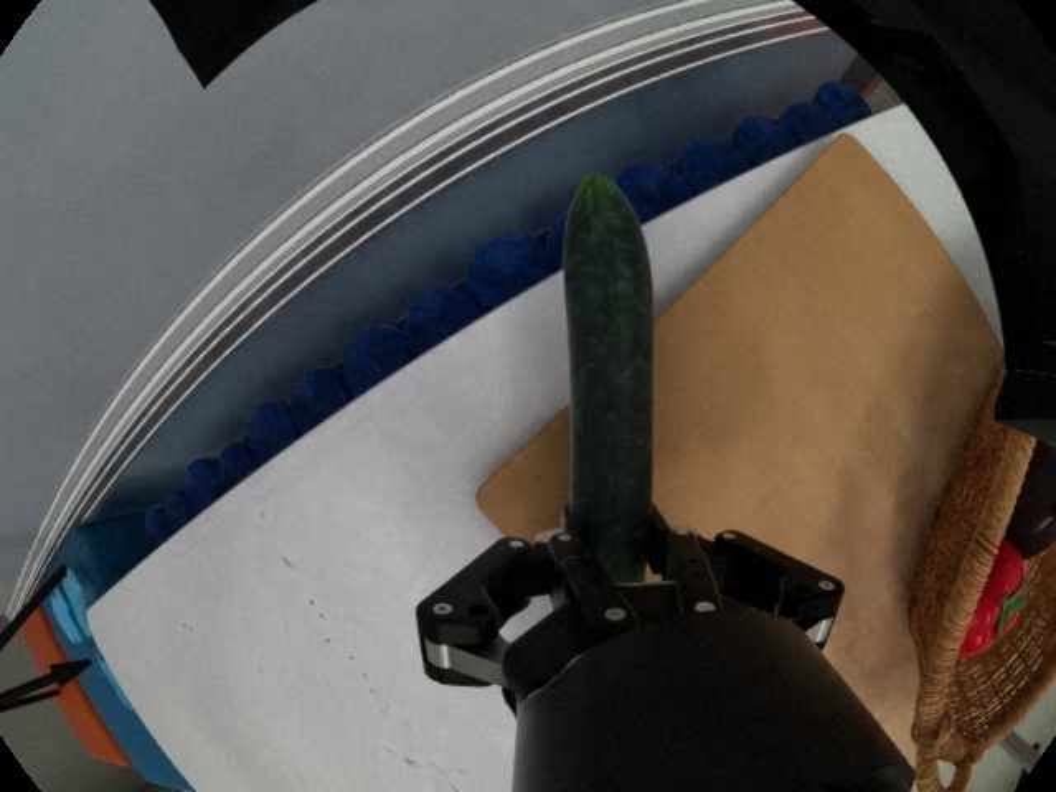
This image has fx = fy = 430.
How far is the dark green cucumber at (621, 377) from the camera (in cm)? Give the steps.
Real size ≈ 3.6 cm
Endpoints: (569, 379), (653, 377)
Size in the image = sqrt((653 - 569)^2 + (379 - 377)^2) = 84 px
Depth = focal length * real size / size in the image = 430 * 3.6 / 84 = 18.4 cm
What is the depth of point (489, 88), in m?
0.296
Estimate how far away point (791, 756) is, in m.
0.034
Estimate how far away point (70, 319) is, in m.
0.227
